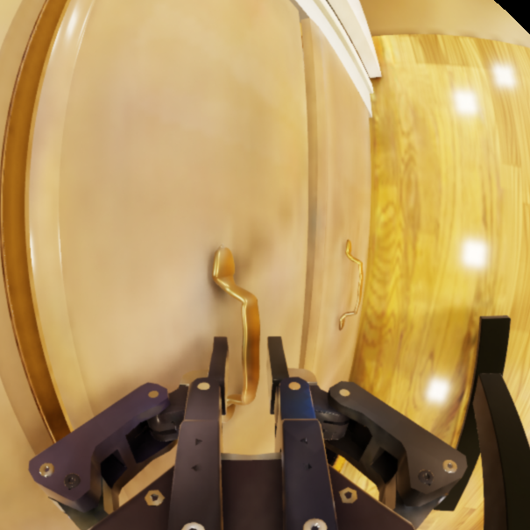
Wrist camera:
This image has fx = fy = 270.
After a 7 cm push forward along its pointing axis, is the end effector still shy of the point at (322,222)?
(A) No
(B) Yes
B
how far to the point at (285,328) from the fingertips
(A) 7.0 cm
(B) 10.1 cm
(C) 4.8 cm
B
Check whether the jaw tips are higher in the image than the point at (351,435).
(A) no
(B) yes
B
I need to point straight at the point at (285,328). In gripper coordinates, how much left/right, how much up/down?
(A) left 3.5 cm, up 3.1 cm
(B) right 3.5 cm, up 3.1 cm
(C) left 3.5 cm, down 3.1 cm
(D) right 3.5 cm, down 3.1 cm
D
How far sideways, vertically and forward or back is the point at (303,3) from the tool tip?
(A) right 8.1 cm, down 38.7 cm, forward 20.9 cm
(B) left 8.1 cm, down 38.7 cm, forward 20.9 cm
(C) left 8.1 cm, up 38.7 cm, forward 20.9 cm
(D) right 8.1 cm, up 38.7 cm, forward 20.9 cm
D
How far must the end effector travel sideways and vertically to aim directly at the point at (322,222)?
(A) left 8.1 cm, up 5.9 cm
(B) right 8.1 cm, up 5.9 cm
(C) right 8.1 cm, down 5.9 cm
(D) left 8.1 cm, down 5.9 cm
B
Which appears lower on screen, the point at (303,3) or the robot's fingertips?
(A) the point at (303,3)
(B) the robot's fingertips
B
